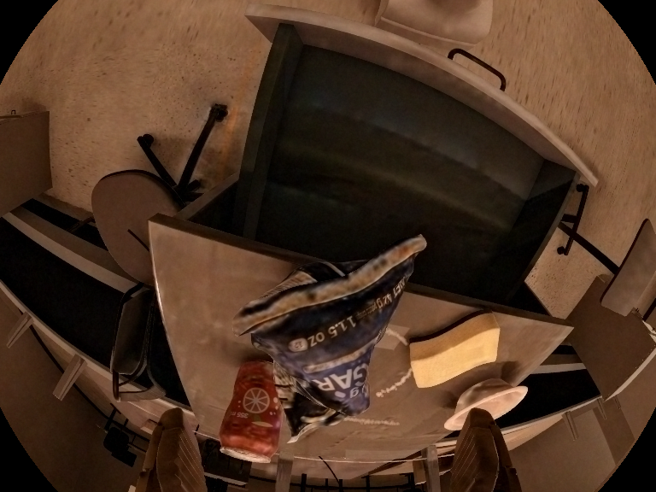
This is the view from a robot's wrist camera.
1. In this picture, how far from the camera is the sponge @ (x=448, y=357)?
about 230 mm
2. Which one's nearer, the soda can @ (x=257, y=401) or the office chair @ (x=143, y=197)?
the soda can
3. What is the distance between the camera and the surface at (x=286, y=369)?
about 135 mm
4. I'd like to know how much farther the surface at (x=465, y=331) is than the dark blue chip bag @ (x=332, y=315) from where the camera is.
about 79 mm
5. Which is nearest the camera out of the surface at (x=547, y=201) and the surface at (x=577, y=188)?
the surface at (x=547, y=201)
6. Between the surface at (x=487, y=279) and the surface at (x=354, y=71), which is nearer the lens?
the surface at (x=354, y=71)
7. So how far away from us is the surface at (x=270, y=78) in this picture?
about 249 mm
